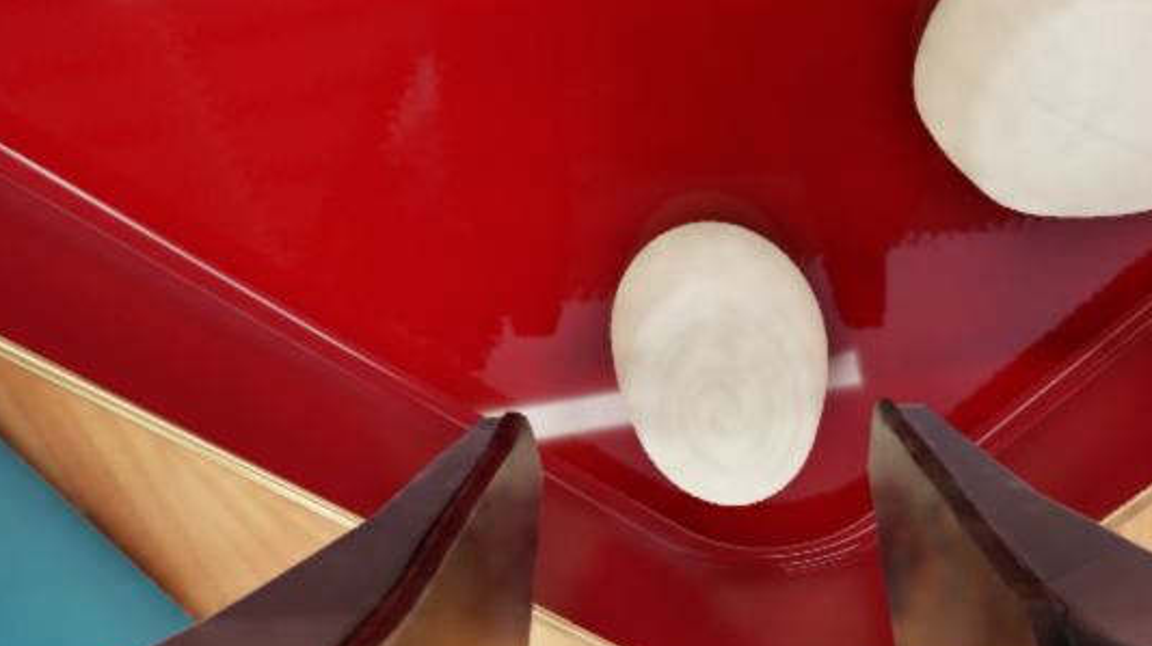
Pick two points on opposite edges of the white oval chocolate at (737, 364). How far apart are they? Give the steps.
Real span ~ 2.6 cm
Edge pixels: (614, 364), (827, 364)
Span in pixels = 827 - 614 = 213 px
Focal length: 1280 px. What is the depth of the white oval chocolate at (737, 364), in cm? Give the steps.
Distance from the camera = focal length * real span / span in pixels = 1280 * 2.6 / 213 = 15.6 cm
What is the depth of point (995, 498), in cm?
11.2
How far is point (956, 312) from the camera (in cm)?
16.2
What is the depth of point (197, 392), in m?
0.151
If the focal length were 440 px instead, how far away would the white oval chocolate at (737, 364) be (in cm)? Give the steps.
Distance from the camera = focal length * real span / span in pixels = 440 * 2.6 / 213 = 5.4 cm
